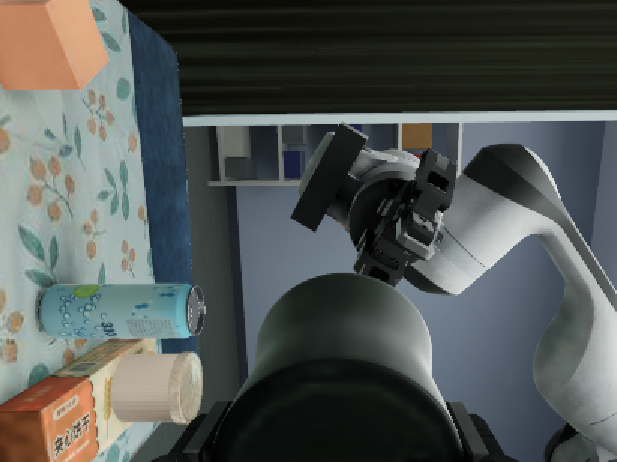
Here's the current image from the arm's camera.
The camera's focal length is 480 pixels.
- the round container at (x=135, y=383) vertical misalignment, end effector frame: 133 mm down
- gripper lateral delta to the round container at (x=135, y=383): 231 mm to the left
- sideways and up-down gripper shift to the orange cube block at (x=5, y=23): 274 mm to the left, 206 mm up
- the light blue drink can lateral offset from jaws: 216 mm to the left
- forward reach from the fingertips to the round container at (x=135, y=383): 299 mm
